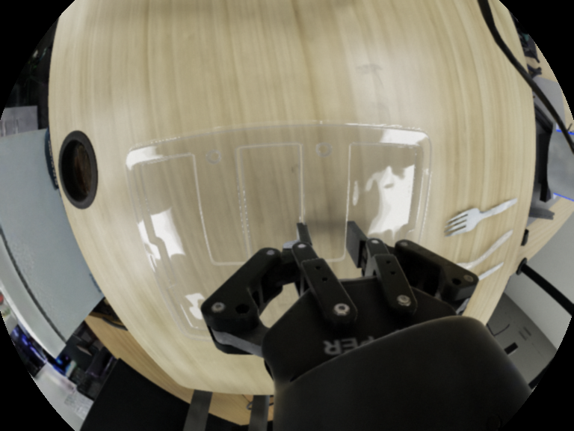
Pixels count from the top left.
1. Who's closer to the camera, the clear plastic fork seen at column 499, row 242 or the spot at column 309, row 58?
spot at column 309, row 58
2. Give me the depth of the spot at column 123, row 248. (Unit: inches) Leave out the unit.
7.2
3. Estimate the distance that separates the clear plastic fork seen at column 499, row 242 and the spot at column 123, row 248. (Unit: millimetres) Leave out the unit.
481
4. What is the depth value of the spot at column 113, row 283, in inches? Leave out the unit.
8.0
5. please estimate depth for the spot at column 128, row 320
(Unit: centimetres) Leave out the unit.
22.8
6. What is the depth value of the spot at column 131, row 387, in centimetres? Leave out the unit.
32.7
